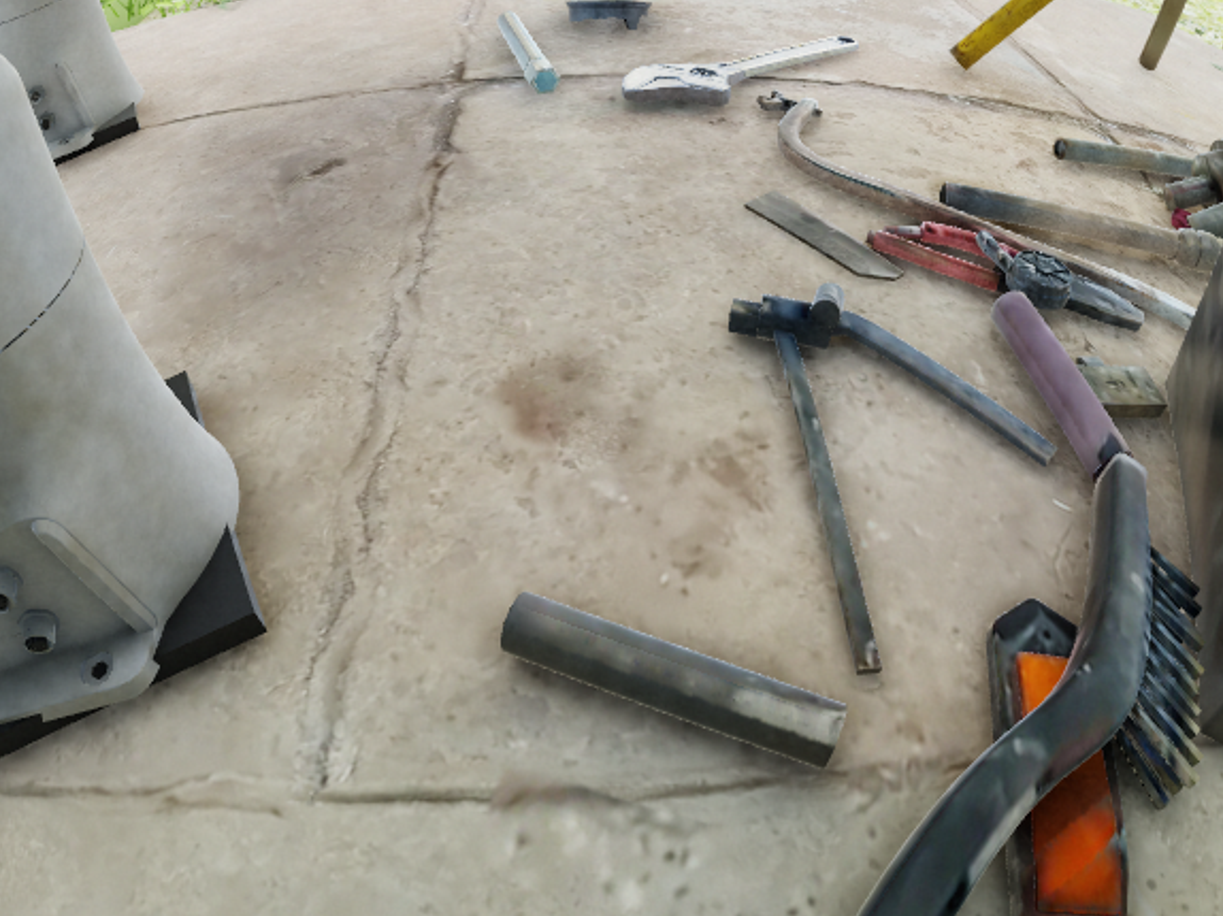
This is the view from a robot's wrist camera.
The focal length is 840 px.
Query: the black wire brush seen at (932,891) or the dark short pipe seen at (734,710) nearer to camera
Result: The black wire brush, I think.
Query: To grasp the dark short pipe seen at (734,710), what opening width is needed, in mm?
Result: Around 24 mm across.
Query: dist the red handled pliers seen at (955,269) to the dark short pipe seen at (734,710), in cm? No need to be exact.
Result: I'd say 34 cm.
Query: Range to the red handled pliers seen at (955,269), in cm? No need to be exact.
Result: Estimated at 46 cm.
